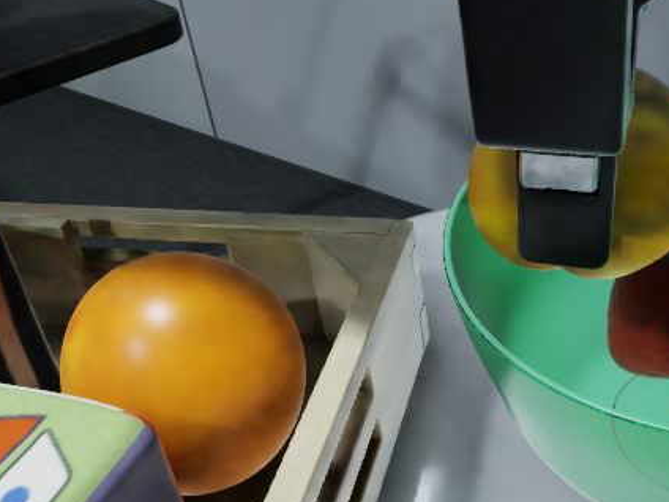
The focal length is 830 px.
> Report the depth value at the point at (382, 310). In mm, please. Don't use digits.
Two hundred fifty-four millimetres.
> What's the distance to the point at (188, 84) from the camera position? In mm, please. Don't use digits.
Two thousand forty-nine millimetres.
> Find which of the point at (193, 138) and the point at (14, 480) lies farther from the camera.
The point at (193, 138).
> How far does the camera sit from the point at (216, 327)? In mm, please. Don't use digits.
Two hundred thirty-three millimetres.
